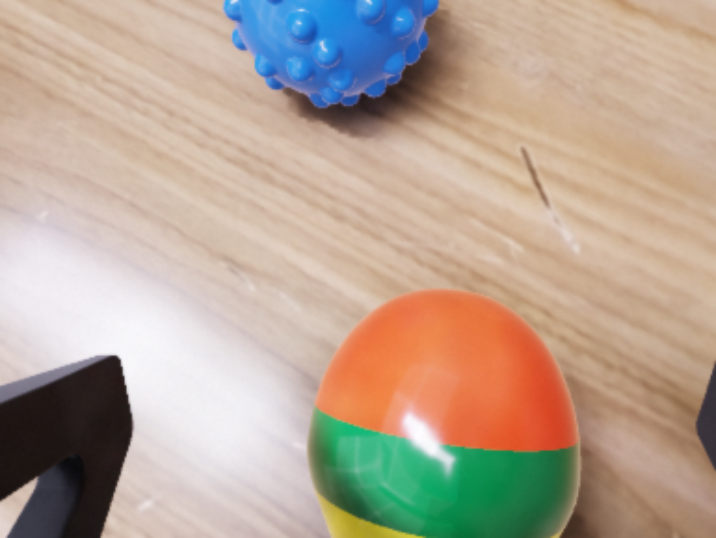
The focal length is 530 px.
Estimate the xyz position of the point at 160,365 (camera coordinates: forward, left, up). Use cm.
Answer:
(15.6, 5.8, -2.8)

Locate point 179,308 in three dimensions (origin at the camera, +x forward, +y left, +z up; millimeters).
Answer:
(160, 54, -12)

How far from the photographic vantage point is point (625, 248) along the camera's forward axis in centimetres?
16.6

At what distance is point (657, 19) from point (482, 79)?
0.216ft

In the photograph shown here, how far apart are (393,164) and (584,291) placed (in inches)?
2.78

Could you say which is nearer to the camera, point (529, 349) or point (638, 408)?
point (529, 349)

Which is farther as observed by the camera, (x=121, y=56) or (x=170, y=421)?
(x=121, y=56)

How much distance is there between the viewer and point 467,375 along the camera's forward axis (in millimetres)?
99

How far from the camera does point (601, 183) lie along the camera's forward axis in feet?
0.56

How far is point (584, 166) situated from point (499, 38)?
53 millimetres

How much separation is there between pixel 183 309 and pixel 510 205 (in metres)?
0.11

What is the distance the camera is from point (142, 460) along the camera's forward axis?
0.15m

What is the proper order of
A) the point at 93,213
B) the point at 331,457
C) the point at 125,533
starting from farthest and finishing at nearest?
the point at 93,213
the point at 125,533
the point at 331,457

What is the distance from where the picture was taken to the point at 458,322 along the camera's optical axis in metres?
0.11

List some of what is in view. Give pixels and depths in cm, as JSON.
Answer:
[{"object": "maraca", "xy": [462, 453], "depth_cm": 9.4}]

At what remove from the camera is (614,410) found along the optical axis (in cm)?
15.5

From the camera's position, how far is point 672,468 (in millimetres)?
152

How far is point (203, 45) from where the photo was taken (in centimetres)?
18.0
